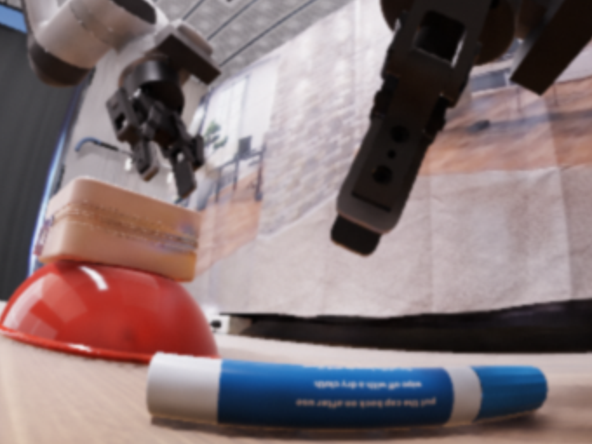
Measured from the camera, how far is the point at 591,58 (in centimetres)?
48.5

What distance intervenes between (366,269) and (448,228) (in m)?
0.172

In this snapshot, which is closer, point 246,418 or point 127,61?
point 246,418

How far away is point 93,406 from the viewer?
0.093 m

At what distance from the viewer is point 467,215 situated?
0.598 metres

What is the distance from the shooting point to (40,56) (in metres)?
0.422

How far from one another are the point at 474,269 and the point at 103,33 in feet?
2.019

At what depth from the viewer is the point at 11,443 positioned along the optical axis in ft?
0.171

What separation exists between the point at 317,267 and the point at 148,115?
488mm

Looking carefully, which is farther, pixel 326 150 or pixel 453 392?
pixel 326 150

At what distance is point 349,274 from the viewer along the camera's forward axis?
2.429ft

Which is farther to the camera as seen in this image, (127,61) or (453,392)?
(127,61)

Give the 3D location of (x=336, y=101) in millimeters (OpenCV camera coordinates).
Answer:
(93, -275, 891)

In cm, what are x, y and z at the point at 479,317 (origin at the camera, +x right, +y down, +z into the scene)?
(30.8, 16.0, 61.3)

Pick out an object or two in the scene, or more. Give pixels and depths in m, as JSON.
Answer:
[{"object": "red bowl", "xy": [47, 307], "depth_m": 0.187}]

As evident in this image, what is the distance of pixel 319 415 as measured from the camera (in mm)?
95

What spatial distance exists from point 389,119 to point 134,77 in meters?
0.392

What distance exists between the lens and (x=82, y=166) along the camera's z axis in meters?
1.953
